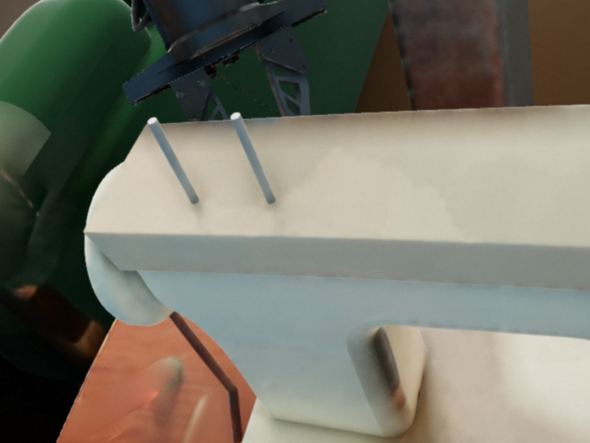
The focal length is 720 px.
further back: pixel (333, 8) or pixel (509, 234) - Pixel (333, 8).
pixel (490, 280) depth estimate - 315 millimeters.
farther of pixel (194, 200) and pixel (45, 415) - Pixel (45, 415).
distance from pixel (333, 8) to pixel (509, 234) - 1553 millimeters.
